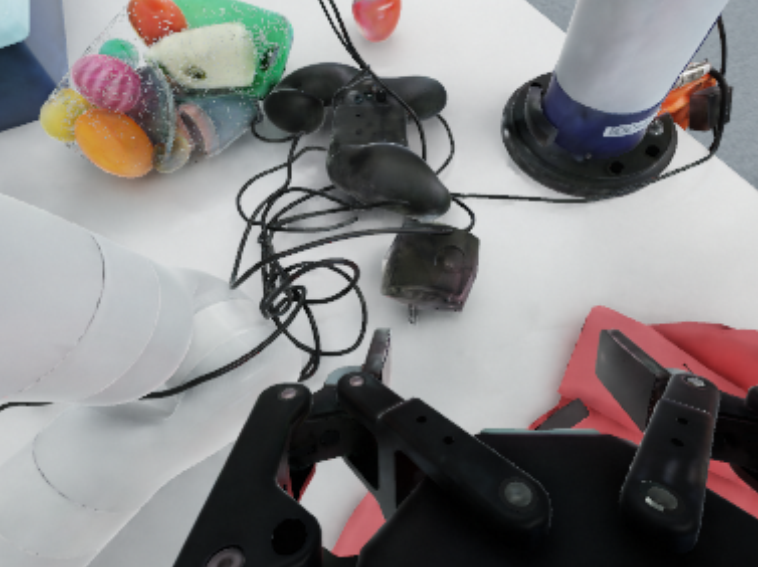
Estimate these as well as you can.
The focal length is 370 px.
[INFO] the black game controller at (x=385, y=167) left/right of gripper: Left.
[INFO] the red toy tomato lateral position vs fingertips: Left 8.4 centimetres.
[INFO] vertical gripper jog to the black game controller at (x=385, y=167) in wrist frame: Up 7.2 centimetres.
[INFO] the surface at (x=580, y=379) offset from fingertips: Right 7.7 centimetres / down 6.5 centimetres / forward 6.9 centimetres.
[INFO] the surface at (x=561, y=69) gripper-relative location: Right 8.3 centimetres / up 14.8 centimetres / forward 18.1 centimetres.
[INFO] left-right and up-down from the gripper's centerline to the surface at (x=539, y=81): Right 8.8 centimetres / up 15.4 centimetres.
